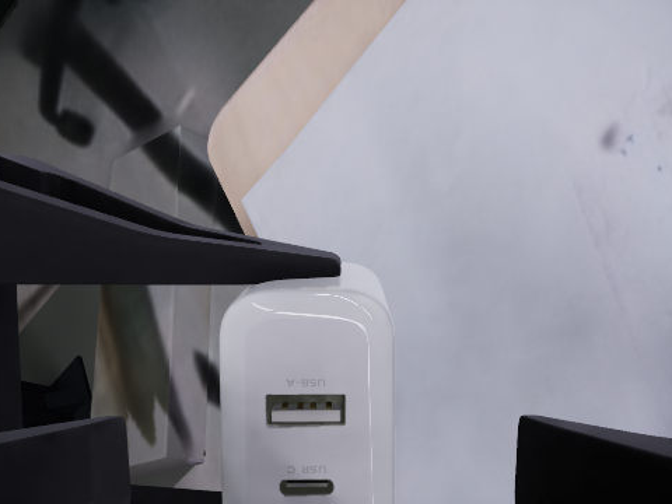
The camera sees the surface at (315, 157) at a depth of 38.8 cm.
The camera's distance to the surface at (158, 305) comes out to 142.8 cm.
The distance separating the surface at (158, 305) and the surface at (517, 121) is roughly 117.4 cm.
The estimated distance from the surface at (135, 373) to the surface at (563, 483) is 137.7 cm.
